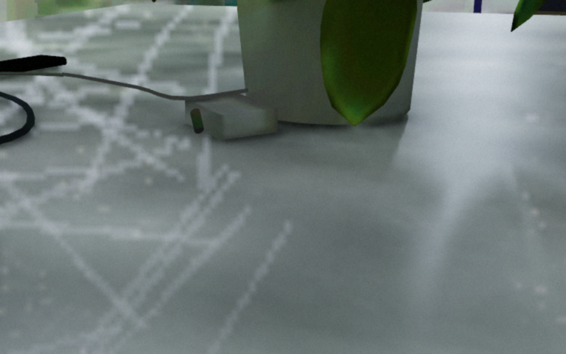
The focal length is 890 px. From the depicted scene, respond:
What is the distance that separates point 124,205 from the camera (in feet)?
1.394

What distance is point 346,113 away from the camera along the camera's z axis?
54.7 centimetres

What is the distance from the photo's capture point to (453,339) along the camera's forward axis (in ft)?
0.927

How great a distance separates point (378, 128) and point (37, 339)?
0.376 meters

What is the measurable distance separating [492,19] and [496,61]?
0.662m

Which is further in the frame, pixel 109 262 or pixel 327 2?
pixel 327 2

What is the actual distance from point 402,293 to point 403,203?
0.118 meters

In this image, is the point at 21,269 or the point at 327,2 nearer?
the point at 21,269

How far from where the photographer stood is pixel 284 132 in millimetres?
599

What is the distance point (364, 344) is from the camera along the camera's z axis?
278mm

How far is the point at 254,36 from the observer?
2.072ft

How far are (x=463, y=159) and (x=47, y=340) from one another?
314mm

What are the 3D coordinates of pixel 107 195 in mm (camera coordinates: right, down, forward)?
(-87, 9, 441)

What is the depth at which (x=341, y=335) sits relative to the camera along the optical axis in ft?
0.932

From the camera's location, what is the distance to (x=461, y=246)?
0.372m

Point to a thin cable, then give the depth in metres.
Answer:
[204, 96], 0.616 metres

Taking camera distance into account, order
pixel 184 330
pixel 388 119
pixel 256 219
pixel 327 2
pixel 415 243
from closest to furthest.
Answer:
pixel 184 330, pixel 415 243, pixel 256 219, pixel 327 2, pixel 388 119

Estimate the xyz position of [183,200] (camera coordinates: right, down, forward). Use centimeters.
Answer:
(-4.9, 1.1, 43.5)
